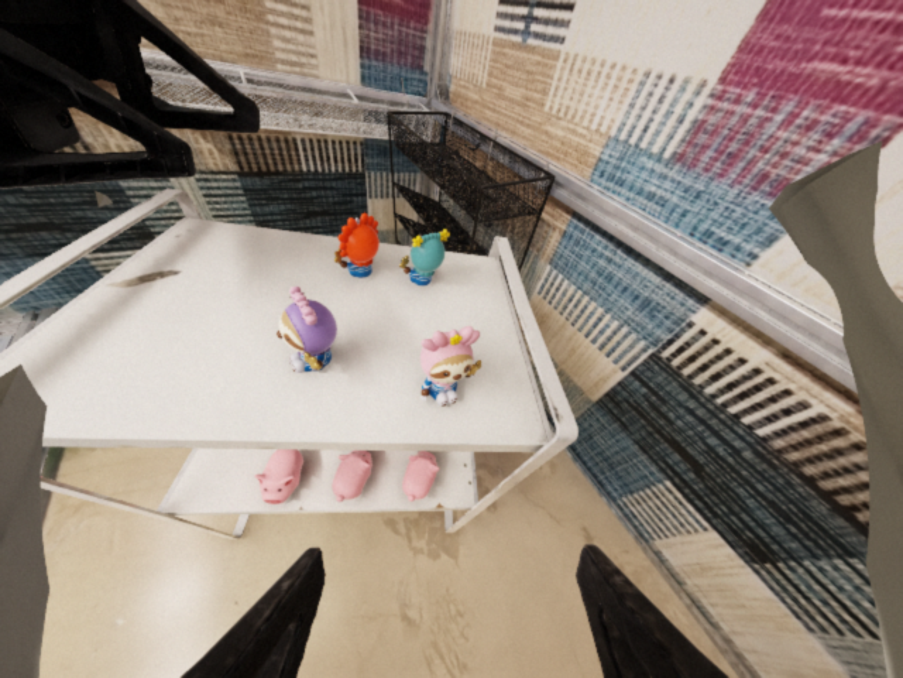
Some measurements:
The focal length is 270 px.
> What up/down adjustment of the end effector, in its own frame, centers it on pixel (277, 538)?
264 mm down
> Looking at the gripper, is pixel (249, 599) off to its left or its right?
left
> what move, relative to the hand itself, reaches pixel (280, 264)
140 mm to the left, 89 mm up, 165 mm forward
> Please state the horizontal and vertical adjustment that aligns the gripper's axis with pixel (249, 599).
241 mm to the left, 294 mm down
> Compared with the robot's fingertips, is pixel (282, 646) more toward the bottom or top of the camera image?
bottom
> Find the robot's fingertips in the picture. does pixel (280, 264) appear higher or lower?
higher
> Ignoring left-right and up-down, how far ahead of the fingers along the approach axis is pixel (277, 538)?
206 mm
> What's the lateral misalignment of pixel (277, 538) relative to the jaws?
233 mm to the left
